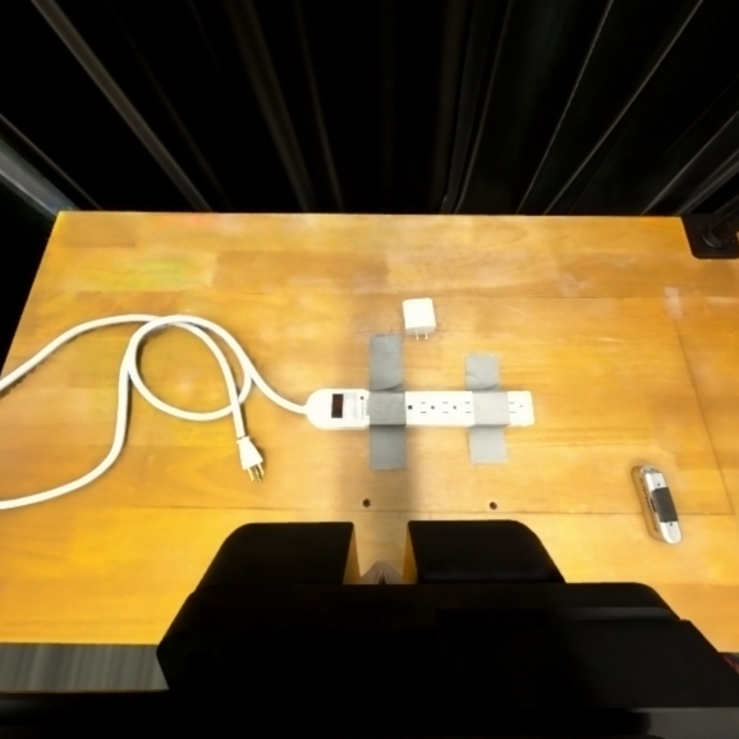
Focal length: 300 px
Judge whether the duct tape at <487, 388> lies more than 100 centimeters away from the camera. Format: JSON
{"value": false}
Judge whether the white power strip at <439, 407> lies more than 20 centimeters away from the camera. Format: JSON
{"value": true}
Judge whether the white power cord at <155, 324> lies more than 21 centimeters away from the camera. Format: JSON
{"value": true}
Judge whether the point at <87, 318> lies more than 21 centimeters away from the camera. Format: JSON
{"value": true}
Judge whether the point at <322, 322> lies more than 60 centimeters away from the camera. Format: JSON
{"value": false}
